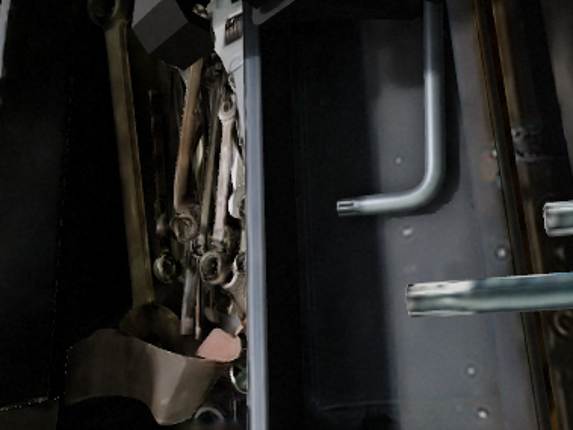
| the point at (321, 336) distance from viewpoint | 246 millimeters. |
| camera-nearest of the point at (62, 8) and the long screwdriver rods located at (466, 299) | The long screwdriver rods located at (466, 299). |
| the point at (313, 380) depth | 242 millimeters. |
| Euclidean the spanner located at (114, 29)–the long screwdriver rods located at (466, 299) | 397 millimeters. |
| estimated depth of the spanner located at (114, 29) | 430 millimeters. |
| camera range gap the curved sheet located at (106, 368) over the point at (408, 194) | 118 millimeters. |
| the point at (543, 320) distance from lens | 191 millimeters. |
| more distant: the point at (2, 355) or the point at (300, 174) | The point at (2, 355). |
